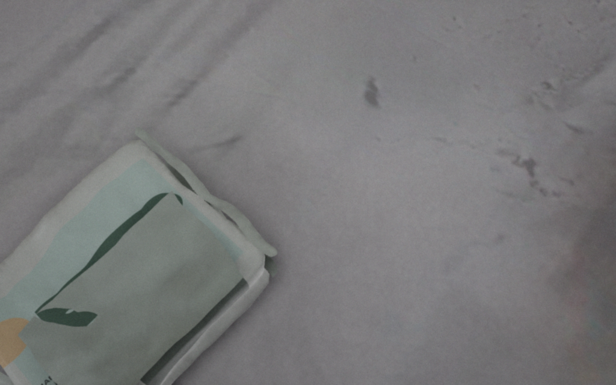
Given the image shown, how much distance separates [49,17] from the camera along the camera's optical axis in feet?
1.111

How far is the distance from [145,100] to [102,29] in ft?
0.183

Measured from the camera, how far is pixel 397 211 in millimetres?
295

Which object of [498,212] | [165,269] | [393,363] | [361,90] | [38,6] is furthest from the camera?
[38,6]

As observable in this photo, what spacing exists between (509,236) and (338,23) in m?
0.155

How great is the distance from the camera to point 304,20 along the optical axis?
0.336m

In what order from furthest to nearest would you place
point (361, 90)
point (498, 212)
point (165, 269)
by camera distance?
1. point (361, 90)
2. point (498, 212)
3. point (165, 269)

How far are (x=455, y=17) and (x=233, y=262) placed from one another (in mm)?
204

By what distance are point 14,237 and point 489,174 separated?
0.816ft

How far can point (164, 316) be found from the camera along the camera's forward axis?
22.7cm

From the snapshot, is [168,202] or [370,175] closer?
[168,202]

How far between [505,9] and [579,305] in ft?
0.573

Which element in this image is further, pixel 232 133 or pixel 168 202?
pixel 232 133

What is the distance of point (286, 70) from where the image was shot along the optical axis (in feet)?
1.066

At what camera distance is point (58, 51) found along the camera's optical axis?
0.331 m

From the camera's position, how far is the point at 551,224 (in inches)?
11.50

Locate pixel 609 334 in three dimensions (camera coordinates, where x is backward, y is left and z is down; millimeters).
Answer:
(-273, -144, 68)

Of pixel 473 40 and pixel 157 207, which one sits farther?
pixel 473 40

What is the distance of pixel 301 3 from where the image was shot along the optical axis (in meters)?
0.340

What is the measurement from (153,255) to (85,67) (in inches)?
5.76

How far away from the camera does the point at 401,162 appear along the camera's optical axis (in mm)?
305

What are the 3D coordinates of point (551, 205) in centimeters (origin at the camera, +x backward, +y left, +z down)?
(-29.6, -12.6, 0.7)

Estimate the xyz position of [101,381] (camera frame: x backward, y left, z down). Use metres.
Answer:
(-0.218, 0.079, 0.072)
